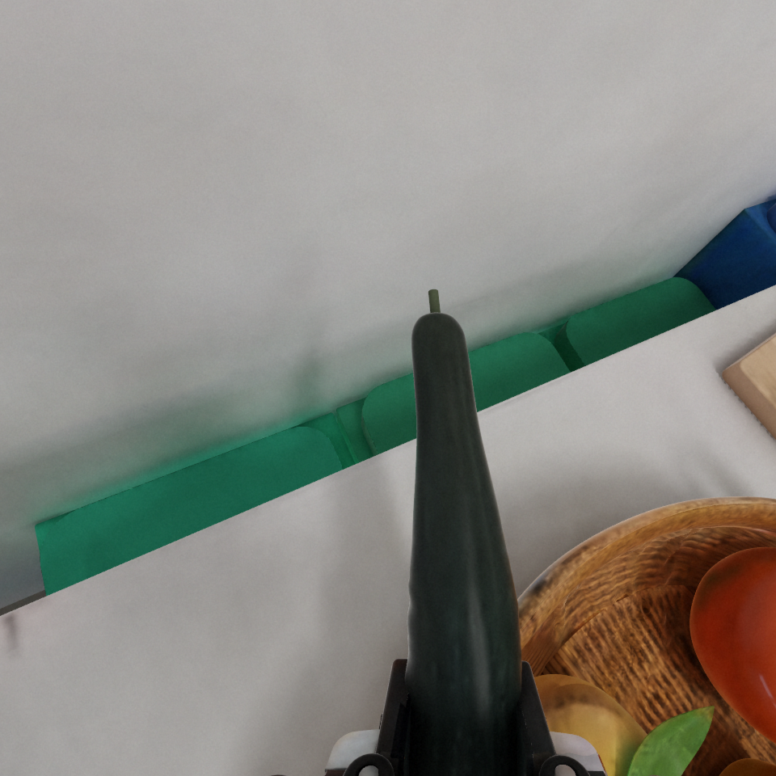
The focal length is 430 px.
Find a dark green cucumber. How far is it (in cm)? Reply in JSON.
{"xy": [472, 659], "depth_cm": 11.7}
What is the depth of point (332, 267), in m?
0.302
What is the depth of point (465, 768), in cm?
11.1
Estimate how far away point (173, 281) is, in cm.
24.8
